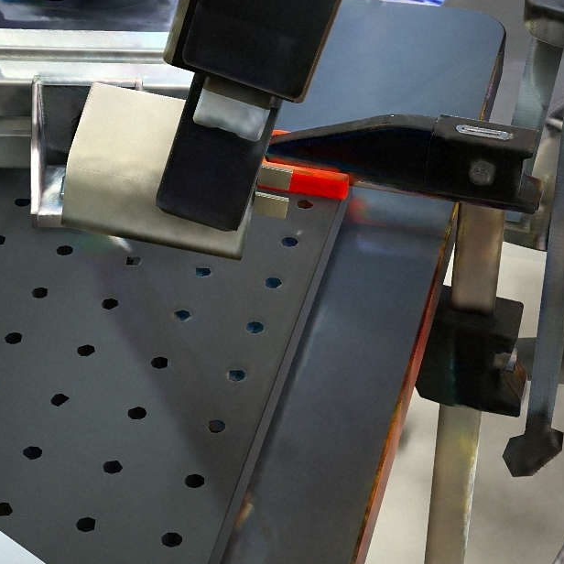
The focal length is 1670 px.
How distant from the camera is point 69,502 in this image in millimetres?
487

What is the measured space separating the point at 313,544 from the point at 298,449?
1.65 inches

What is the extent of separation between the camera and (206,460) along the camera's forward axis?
503mm

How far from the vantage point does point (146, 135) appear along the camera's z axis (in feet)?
1.369

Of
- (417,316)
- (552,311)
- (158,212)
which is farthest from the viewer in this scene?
(552,311)

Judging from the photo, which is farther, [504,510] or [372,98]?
[504,510]

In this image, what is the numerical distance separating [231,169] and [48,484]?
141 millimetres

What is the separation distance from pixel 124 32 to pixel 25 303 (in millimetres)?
128

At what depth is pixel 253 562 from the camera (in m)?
0.486

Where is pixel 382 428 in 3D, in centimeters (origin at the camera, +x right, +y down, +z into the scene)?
(3.2, 4.7, 53.5)

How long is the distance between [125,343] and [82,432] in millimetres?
45

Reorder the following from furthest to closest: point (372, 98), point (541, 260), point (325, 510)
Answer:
point (541, 260) > point (372, 98) > point (325, 510)

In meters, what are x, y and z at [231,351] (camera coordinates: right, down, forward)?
(-0.017, 0.023, 0.545)

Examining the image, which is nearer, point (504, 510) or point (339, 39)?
point (339, 39)

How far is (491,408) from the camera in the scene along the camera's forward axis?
657 mm

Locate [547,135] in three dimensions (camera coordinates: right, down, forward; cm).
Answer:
(21.2, -11.6, 133.3)

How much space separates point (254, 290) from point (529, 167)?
0.659m

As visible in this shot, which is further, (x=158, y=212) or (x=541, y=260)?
(x=541, y=260)

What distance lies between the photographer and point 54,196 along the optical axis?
0.603m

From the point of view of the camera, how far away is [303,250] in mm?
591

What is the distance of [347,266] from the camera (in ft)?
1.986

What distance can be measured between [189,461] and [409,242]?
0.507 feet

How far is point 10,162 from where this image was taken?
2.055ft
